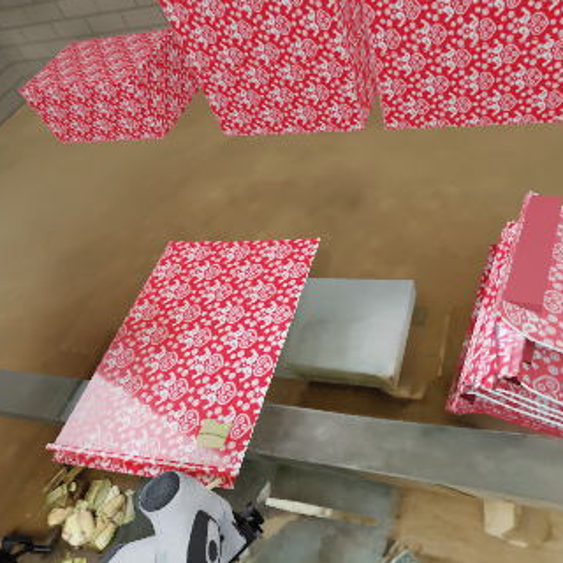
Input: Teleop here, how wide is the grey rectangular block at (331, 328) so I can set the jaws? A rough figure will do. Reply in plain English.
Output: About 0.3 meters across.
